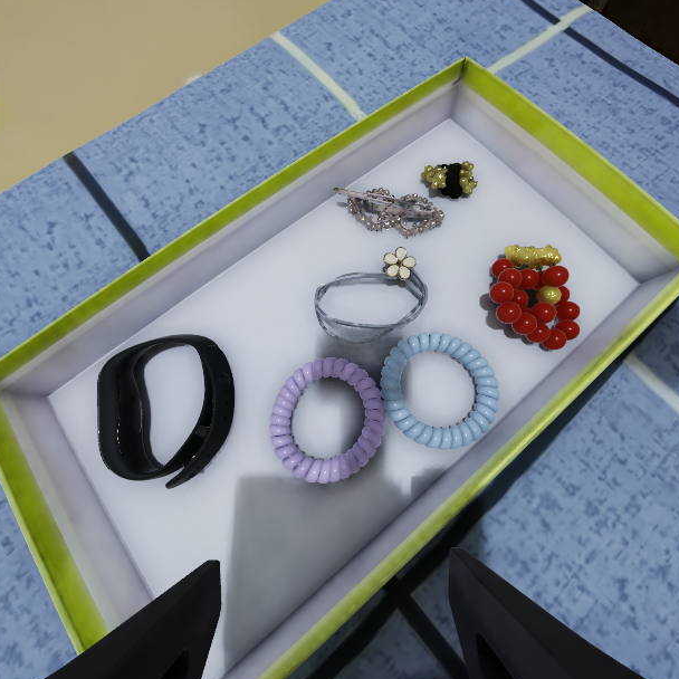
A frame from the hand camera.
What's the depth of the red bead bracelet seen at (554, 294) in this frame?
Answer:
Approx. 0.132 m
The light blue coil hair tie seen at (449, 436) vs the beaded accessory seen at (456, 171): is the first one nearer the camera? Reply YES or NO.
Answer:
YES
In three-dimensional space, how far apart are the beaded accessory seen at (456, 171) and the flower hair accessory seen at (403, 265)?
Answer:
Approx. 0.065 m
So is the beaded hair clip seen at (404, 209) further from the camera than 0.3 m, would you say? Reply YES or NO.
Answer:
NO
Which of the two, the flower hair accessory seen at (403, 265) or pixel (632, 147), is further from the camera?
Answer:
Pixel (632, 147)
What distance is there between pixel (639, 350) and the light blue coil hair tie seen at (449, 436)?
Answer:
Approx. 0.114 m
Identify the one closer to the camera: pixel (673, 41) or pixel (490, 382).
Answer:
Pixel (490, 382)
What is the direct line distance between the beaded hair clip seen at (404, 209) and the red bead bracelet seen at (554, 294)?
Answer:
Approx. 0.085 m
